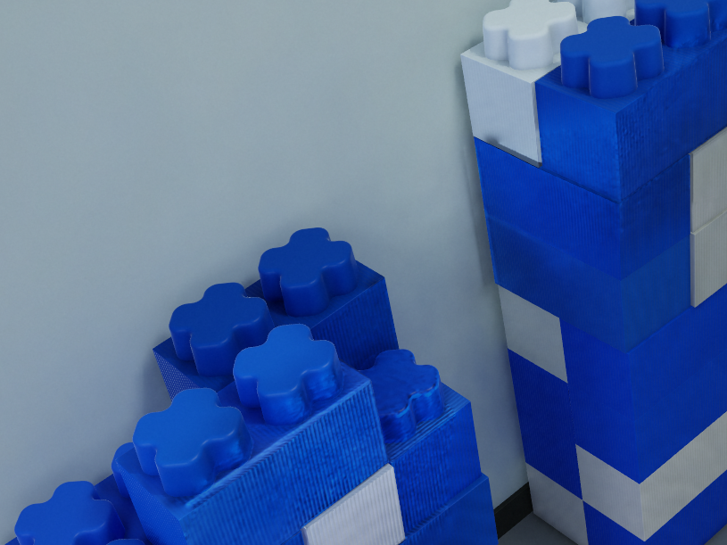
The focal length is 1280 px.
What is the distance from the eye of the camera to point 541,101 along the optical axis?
6.041 ft

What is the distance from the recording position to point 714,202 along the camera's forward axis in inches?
77.99

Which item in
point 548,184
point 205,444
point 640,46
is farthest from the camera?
point 548,184

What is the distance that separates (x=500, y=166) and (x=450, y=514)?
0.549 meters

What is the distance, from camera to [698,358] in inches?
84.44

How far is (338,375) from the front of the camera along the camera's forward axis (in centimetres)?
160.5

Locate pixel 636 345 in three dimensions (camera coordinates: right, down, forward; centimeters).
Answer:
(43.0, 11.5, 201.4)

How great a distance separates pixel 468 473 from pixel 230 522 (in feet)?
1.403

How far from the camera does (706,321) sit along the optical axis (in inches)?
83.15

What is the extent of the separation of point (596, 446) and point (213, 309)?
33.01 inches

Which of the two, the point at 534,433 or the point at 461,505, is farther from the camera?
the point at 534,433

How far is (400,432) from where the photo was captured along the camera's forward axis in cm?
172.4

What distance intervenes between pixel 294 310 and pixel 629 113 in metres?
0.529

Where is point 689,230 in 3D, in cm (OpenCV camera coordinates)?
(50.0, -6.4, 197.0)

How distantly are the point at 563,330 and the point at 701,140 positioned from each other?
0.403m

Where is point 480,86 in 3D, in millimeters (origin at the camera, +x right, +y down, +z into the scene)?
(177, -281, 1940)

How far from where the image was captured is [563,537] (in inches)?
98.79

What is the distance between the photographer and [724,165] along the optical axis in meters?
1.952

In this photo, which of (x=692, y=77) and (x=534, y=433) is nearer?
(x=692, y=77)

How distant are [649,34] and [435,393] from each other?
0.575 metres

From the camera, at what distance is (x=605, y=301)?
1.972 metres

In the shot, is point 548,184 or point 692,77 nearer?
point 692,77

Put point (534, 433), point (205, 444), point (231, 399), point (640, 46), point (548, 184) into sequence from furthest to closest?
point (534, 433) > point (548, 184) > point (640, 46) > point (231, 399) > point (205, 444)
